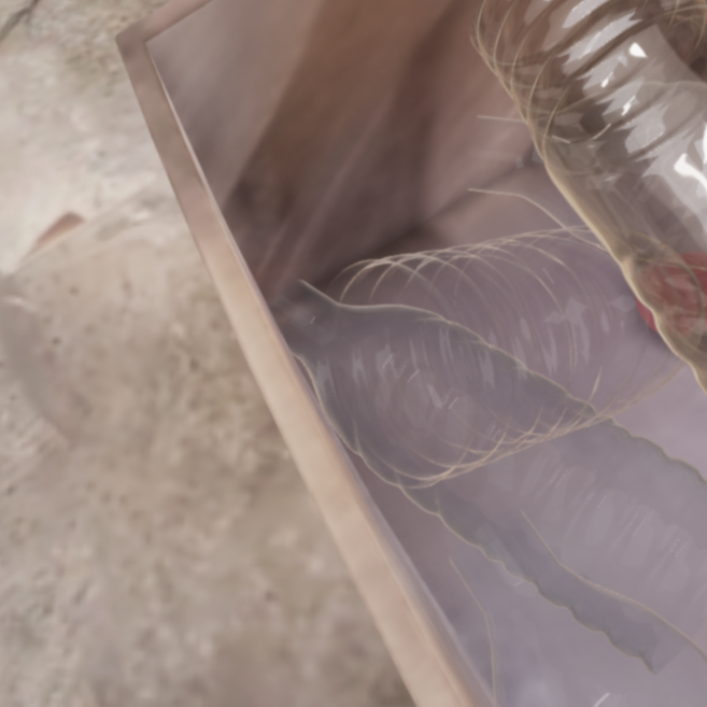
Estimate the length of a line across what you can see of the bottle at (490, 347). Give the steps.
Real size ~ 5.9 cm
Edges: (453, 247), (527, 447)
Apparent size = sqrt((527 - 453)**2 + (447 - 247)**2) = 213 px
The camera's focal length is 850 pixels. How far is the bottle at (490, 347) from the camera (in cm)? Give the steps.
Depth = focal length * real size / apparent size = 850 * 5.9 / 213 = 23.5 cm
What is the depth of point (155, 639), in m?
0.323
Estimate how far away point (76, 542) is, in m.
0.343
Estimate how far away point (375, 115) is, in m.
0.283
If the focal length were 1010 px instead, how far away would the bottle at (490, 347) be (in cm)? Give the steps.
Depth = focal length * real size / apparent size = 1010 * 5.9 / 213 = 28.0 cm
